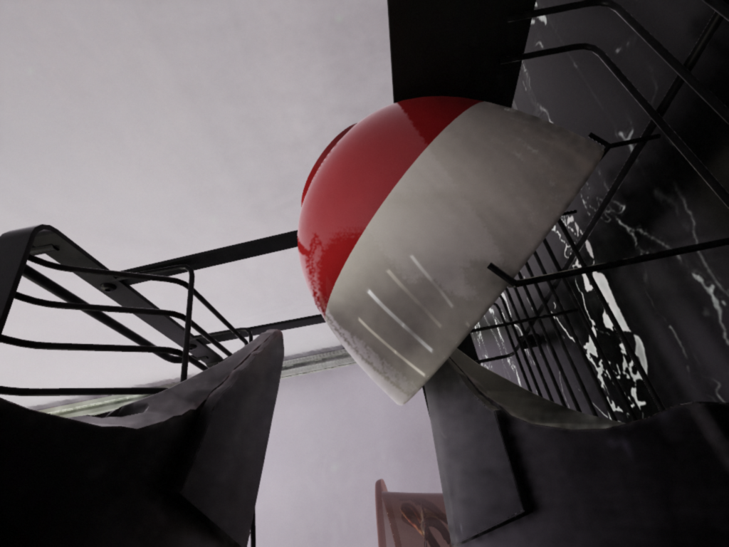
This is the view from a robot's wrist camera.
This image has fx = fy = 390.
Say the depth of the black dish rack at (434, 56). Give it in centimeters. about 14.2 cm
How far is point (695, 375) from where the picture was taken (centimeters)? about 15.2 cm
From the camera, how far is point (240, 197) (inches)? about 14.7 in
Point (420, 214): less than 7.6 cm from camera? no
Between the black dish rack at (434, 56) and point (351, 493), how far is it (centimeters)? about 73.7 cm
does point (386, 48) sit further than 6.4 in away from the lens yes
